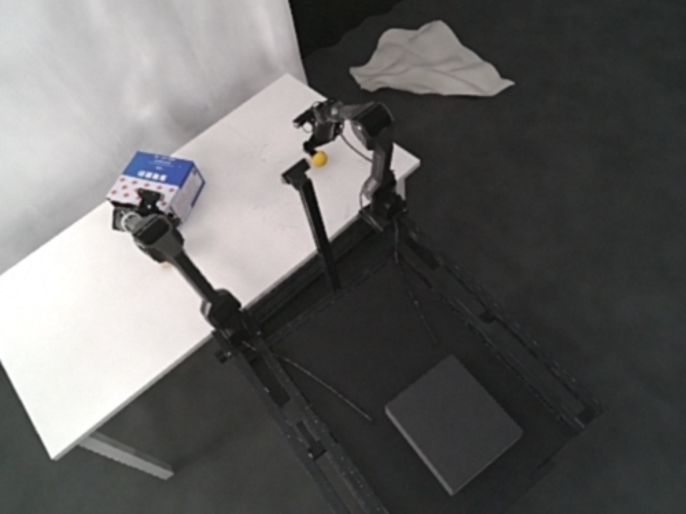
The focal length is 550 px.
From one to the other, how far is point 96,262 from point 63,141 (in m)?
0.493

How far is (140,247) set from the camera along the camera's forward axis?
53.02 inches

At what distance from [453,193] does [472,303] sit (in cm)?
60.0

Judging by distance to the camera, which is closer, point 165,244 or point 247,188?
point 165,244

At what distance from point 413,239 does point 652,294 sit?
1227 mm

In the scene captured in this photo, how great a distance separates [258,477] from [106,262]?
1.015 metres

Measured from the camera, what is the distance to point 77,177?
2.101m

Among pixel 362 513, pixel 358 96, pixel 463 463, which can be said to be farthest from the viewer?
pixel 358 96

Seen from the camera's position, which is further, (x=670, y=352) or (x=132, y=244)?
(x=670, y=352)

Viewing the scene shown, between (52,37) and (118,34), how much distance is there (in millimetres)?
210

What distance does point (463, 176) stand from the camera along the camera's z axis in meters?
2.751

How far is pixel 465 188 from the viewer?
2711mm

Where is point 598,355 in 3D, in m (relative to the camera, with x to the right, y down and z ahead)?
(1.026, 0.396, 2.214)

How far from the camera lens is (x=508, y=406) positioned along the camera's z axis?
144.7 centimetres

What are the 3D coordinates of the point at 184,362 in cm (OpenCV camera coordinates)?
(-70.7, 47.1, 242.3)

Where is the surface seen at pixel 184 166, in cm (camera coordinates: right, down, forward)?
(-53.4, -30.5, 183.0)

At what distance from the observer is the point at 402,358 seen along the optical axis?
154.9cm

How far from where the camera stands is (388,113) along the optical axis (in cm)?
138.7

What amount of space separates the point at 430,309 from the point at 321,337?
0.331 m

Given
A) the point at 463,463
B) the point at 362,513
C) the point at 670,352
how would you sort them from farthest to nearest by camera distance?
the point at 670,352, the point at 362,513, the point at 463,463

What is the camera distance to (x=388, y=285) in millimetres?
1671

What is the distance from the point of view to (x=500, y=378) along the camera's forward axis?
148.6 cm
